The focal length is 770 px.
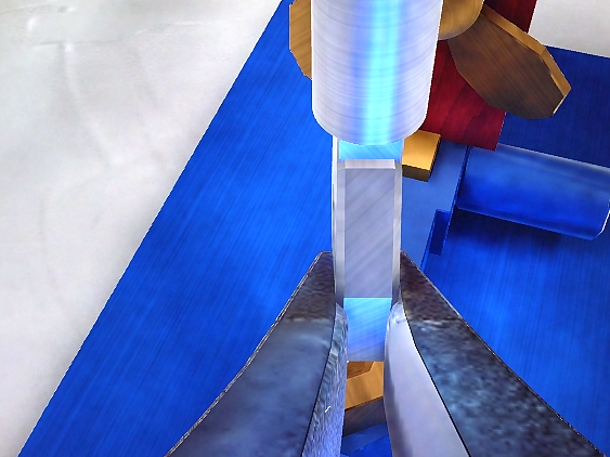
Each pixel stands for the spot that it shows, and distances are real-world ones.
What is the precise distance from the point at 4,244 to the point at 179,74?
0.267 ft

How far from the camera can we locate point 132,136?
236 mm

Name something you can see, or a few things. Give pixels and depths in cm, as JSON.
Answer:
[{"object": "blue pin", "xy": [527, 192], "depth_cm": 17.4}]

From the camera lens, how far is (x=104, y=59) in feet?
0.851

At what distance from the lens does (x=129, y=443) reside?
162 mm

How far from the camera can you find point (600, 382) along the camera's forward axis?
17.1 centimetres

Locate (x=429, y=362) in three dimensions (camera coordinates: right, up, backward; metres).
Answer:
(0.014, -0.015, -0.086)

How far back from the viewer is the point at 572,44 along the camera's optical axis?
0.266 meters

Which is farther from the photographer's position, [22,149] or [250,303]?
[22,149]

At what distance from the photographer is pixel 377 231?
95mm

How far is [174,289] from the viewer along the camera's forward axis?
187mm

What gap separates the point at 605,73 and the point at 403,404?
0.183 m

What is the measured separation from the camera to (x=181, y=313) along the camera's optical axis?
18.3cm

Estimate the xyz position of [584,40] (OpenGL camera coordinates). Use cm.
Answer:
(9.7, 6.5, -26.7)

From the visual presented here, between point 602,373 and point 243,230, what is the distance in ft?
0.305

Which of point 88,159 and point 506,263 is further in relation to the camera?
point 88,159

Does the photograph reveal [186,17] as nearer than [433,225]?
No

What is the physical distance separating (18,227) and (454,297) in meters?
0.119
